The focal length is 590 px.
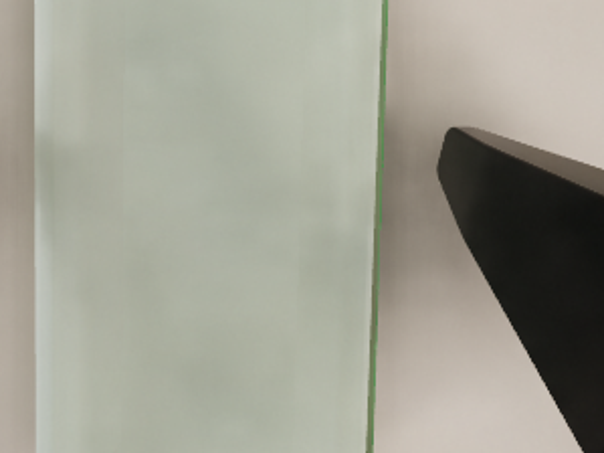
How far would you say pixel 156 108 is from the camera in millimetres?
98

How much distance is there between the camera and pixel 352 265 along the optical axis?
0.112m

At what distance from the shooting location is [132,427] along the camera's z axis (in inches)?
4.20

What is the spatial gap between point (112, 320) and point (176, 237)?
0.019m

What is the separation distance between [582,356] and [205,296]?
5.6 centimetres

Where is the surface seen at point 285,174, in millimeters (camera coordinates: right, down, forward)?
(-3, -9, 106)

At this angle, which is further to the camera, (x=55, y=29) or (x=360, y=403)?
(x=360, y=403)

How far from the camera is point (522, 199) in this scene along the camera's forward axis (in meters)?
0.099

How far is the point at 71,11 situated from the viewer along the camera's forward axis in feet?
0.301

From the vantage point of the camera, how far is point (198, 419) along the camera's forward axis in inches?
4.31

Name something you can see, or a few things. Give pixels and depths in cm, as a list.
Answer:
- green rectangular block (180,391): 10.8 cm

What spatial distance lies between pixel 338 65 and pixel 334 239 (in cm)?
3.1

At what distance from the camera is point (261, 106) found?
0.336ft

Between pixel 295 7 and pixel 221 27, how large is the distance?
0.013 metres

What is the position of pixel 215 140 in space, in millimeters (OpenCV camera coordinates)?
(-15, -15, 101)

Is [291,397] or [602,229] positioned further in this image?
[291,397]

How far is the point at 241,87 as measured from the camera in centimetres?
10.1
